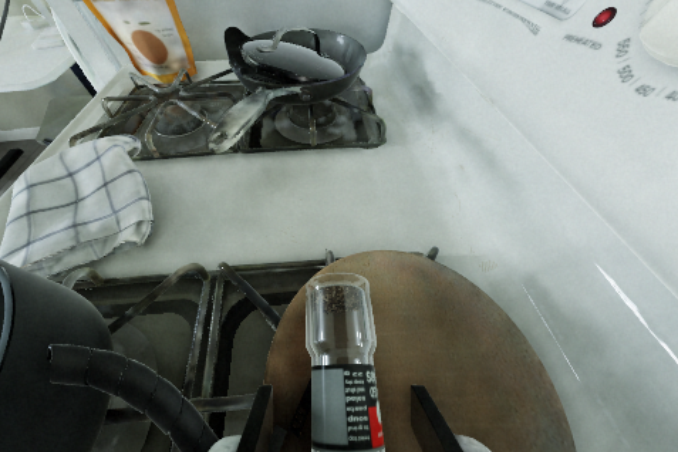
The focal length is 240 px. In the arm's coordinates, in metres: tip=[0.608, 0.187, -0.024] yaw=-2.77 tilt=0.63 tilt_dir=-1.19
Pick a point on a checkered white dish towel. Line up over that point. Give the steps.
Checkered white dish towel: pixel (73, 203)
Spot straight below the gripper: (338, 391)
Gap right in the image ≈ -0.286 m
Gap up in the image ≈ 0.164 m
Image right, in the arm's axes = (cos(yaw), sin(yaw)) = (cos(-2.77), sin(-2.77)) = (-0.932, -0.363)
Image up, in the arm's axes = (-sin(yaw), cos(yaw)) = (0.363, -0.932)
Move = gap right × image right + gap up × image up = -0.286 × (-0.932, -0.363) + 0.164 × (0.363, -0.932) = (0.326, -0.049) m
Target = tip + move = (0.608, 0.187) + (0.326, -0.049) = (0.934, 0.138) m
Distance to move = √(0.326² + (-0.049)²) = 0.330 m
Lined up before moving (within 0.02 m)? 0.330 ≥ 0.02, so no
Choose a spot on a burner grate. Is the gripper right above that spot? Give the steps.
Burner grate: pixel (225, 269)
Spot straight below the gripper: (338, 391)
Gap right in the image ≈ -0.092 m
Gap up in the image ≈ 0.082 m
Image right, in the arm's axes = (cos(yaw), sin(yaw)) = (cos(-2.77), sin(-2.77)) = (-0.932, -0.363)
Image up, in the arm's axes = (-sin(yaw), cos(yaw)) = (0.363, -0.932)
Move = gap right × image right + gap up × image up = -0.092 × (-0.932, -0.363) + 0.082 × (0.363, -0.932) = (0.116, -0.043) m
Target = tip + move = (0.608, 0.187) + (0.116, -0.043) = (0.724, 0.144) m
Distance to move = √(0.116² + (-0.043)²) = 0.124 m
Lined up (within 0.02 m)? 0.124 ≥ 0.02, so no
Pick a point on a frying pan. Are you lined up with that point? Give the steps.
Frying pan: pixel (316, 91)
Spot straight below the gripper: (338, 391)
Gap right in the image ≈ -0.014 m
Gap up in the image ≈ 0.307 m
Image right, in the arm's axes = (cos(yaw), sin(yaw)) = (cos(-2.77), sin(-2.77)) = (-0.932, -0.363)
Image up, in the arm's axes = (-sin(yaw), cos(yaw)) = (0.363, -0.932)
Move = gap right × image right + gap up × image up = -0.014 × (-0.932, -0.363) + 0.307 × (0.363, -0.932) = (0.124, -0.281) m
Target = tip + move = (0.608, 0.187) + (0.124, -0.281) = (0.732, -0.094) m
Distance to move = √(0.124² + (-0.281)²) = 0.307 m
Lined up (within 0.02 m)? 0.307 ≥ 0.02, so no
